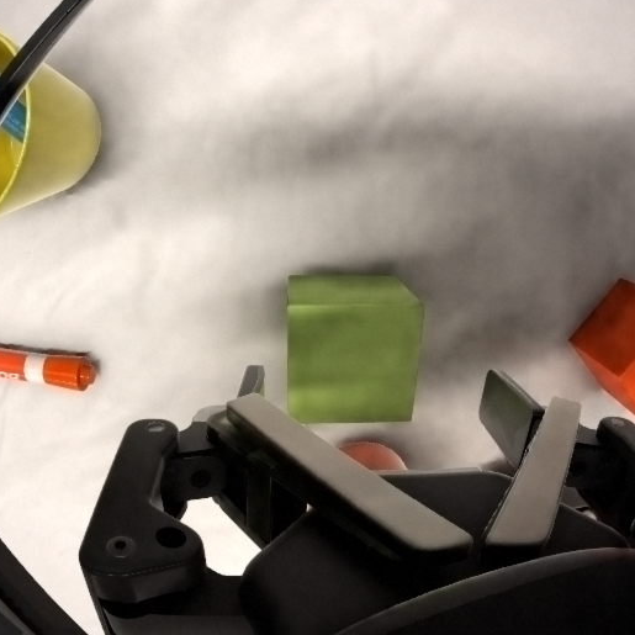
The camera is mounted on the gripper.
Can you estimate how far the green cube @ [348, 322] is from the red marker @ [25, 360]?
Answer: 7.0 inches
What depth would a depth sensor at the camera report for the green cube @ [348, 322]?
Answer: 6.8 inches
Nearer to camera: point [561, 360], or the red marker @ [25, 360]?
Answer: the red marker @ [25, 360]
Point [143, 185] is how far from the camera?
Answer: 7.9 inches
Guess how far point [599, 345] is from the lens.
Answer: 8.4 inches
